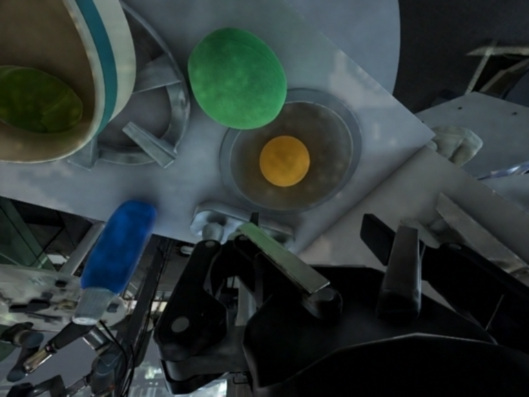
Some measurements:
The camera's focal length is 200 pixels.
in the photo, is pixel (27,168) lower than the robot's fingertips no
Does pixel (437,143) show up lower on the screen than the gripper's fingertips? no
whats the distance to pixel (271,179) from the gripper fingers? approx. 9.6 cm
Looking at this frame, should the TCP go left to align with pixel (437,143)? no
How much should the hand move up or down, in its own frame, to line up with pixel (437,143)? up 4.8 cm
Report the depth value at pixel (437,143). approx. 31.8 cm
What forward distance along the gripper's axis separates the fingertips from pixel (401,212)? approx. 5.9 cm
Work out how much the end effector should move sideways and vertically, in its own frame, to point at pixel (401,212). right 11.9 cm / down 2.1 cm
